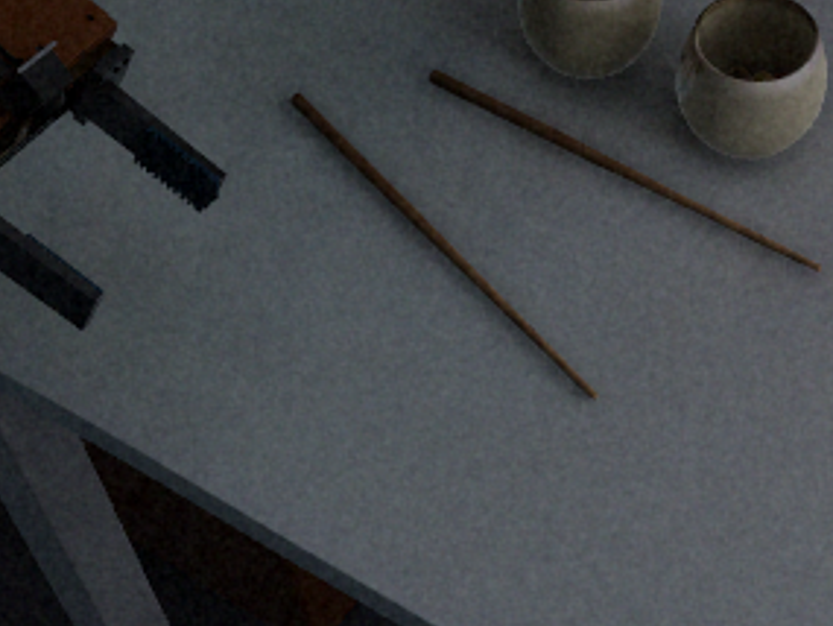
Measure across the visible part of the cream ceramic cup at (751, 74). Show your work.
Physical span ≈ 7.7 cm
Edges: (675, 74), (827, 74)
Apparent span = 827 - 675 = 152 px
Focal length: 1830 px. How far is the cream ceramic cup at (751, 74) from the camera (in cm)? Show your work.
Depth = focal length · physical span / apparent span = 1830 · 7.7 / 152 = 92.7 cm
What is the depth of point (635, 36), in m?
0.966
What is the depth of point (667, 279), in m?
0.927
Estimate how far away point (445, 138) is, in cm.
98.0
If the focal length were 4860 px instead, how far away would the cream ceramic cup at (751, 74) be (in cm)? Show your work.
Depth = focal length · physical span / apparent span = 4860 · 7.7 / 152 = 246.2 cm
